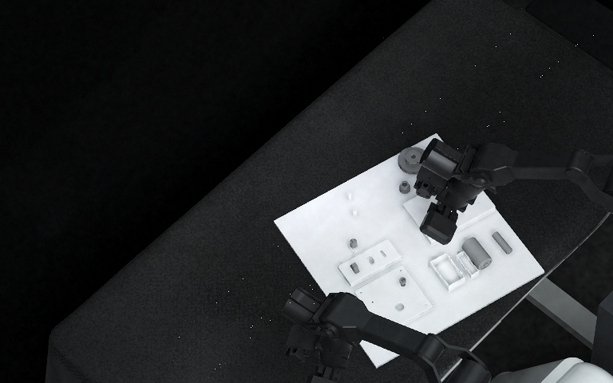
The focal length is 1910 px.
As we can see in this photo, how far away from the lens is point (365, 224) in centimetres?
376.9

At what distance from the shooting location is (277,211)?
12.486 feet

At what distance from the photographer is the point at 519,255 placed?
371.1 cm

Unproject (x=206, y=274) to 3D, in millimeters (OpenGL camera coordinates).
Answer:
(-196, -163, -3735)

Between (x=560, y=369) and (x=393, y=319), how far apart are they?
0.328m

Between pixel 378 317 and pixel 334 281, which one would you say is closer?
pixel 378 317

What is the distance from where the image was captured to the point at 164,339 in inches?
144.26

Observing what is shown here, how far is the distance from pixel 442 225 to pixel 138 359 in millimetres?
633

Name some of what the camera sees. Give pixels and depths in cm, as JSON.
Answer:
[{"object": "large grey cylinder", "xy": [474, 246], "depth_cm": 368.9}]

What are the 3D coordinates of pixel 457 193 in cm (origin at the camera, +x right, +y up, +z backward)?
(28.1, -0.4, -355.3)

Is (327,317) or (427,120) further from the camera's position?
(427,120)

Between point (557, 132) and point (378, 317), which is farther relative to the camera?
point (557, 132)

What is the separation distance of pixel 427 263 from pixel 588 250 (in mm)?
1014

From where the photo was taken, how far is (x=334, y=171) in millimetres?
3848

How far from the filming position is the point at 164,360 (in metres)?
3.640

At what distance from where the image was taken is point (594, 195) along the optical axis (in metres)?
3.345

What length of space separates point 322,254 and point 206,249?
0.231 meters

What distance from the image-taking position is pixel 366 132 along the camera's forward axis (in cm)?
389.3
